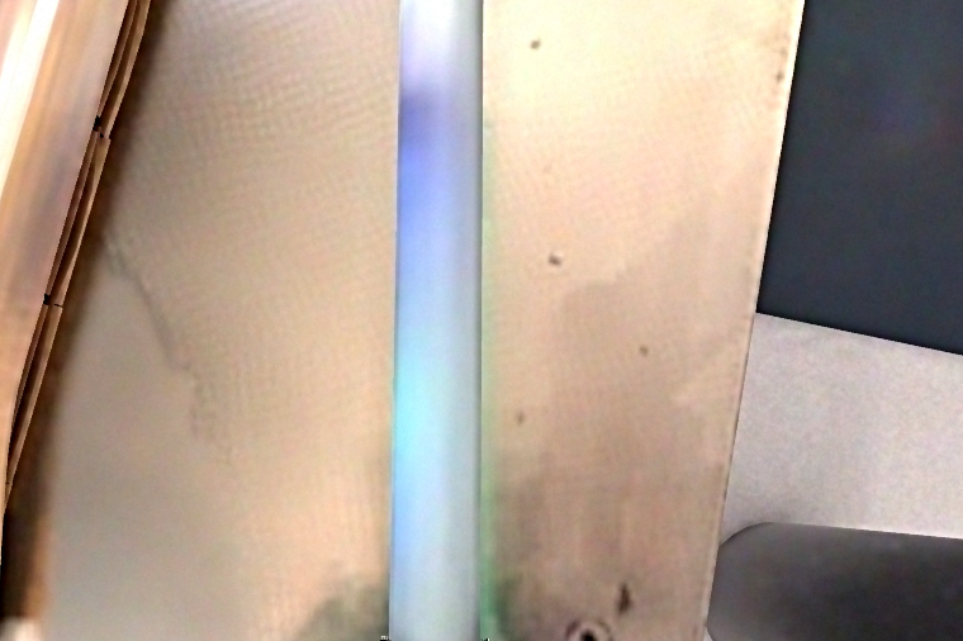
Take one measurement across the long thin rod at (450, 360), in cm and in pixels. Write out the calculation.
Real size: about 1.3 cm
Edge pixels: (394, 360), (481, 361)
Size in the image = sqrt((481 - 394)^2 + (361 - 360)^2) = 87 px
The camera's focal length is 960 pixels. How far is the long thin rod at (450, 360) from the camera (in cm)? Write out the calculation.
Distance = focal length * real size / size in the image = 960 * 1.3 / 87 = 14.3 cm
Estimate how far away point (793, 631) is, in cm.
58.5
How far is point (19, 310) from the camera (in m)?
0.200
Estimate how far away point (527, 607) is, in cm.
20.4
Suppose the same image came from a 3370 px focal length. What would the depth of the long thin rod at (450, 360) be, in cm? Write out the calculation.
Distance = focal length * real size / size in the image = 3370 * 1.3 / 87 = 50.4 cm
